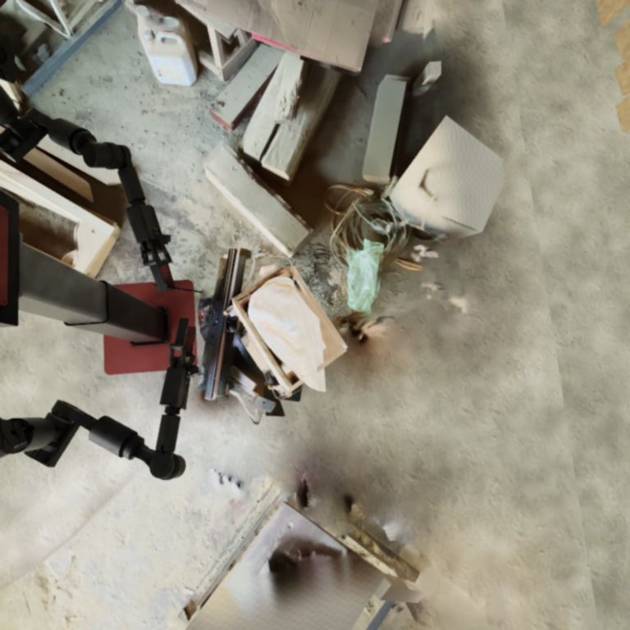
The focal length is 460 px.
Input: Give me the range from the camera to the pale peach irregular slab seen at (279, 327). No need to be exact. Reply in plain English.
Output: The pale peach irregular slab seen at (279, 327) sits 112 cm from the camera.
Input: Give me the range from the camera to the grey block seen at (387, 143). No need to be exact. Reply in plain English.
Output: The grey block seen at (387, 143) sits 256 cm from the camera.
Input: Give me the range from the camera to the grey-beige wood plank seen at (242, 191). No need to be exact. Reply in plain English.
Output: The grey-beige wood plank seen at (242, 191) sits 243 cm from the camera.
